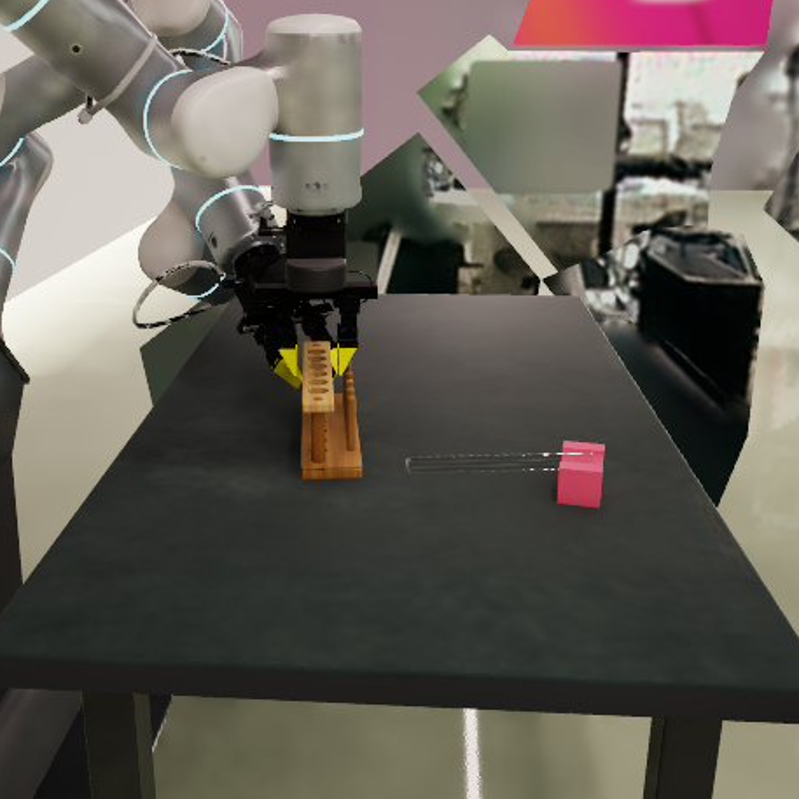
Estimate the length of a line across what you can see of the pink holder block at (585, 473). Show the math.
True span ~ 4.2 cm
Edge pixels: (558, 472), (601, 475)
Apparent span = sqrt((601 - 558)**2 + (475 - 472)**2) = 43 px
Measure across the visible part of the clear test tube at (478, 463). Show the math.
True span ~ 19.6 cm
Edge pixels: (405, 465), (594, 460)
Apparent span = sqrt((594 - 405)**2 + (465 - 460)**2) = 189 px
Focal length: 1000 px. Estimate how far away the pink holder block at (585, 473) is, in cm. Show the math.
Distance from the camera = focal length * true span / apparent span = 1000 * 4.2 / 43 = 97.7 cm
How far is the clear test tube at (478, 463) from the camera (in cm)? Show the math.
Distance from the camera = focal length * true span / apparent span = 1000 * 19.6 / 189 = 103.7 cm
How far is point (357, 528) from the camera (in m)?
0.97
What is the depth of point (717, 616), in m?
0.81
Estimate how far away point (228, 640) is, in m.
0.78
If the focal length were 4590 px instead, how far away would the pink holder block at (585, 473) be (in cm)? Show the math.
Distance from the camera = focal length * true span / apparent span = 4590 * 4.2 / 43 = 448.3 cm
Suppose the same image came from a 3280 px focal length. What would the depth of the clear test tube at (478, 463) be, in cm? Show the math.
Distance from the camera = focal length * true span / apparent span = 3280 * 19.6 / 189 = 340.1 cm
